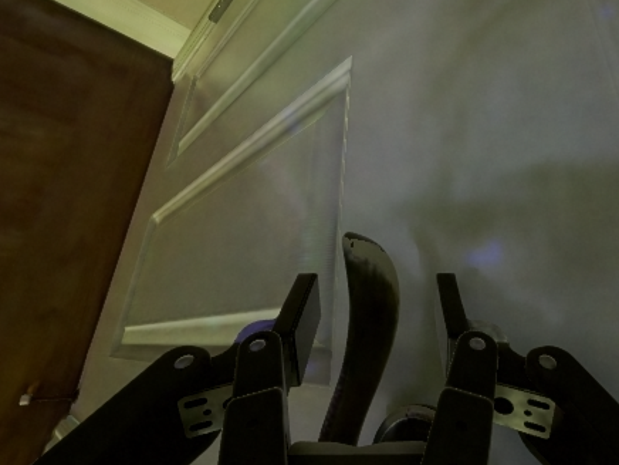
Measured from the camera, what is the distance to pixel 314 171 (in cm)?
29.6

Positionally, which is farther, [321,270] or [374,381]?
[321,270]

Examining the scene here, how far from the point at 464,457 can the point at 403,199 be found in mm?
147

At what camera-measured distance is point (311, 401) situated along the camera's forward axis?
22.9 centimetres

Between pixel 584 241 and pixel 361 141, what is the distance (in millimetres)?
164

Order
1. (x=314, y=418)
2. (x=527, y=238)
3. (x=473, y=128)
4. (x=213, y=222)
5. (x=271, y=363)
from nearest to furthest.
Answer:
(x=271, y=363) → (x=527, y=238) → (x=473, y=128) → (x=314, y=418) → (x=213, y=222)

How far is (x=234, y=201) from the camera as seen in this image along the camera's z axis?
42.5 centimetres

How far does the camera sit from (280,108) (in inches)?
15.19

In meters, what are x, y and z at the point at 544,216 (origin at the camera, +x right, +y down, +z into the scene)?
(0.097, -0.006, 0.125)

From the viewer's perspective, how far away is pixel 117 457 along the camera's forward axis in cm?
9.4

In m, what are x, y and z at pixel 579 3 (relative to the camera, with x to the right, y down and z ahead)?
(0.123, -0.105, 0.124)

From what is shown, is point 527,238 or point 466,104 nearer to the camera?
point 527,238

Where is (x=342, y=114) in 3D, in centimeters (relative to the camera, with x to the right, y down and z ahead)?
(3.1, -10.4, 29.5)

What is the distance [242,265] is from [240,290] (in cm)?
2.5

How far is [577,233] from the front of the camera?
0.373 feet

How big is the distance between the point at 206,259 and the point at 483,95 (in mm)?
364

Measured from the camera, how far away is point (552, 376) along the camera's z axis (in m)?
0.082

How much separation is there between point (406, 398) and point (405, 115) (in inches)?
6.27

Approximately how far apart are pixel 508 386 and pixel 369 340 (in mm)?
49

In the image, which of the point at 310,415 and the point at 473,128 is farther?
the point at 310,415

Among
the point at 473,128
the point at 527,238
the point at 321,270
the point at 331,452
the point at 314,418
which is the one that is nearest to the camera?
the point at 331,452

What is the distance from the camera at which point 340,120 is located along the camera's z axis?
29.5cm

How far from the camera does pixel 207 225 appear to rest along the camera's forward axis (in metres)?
0.479
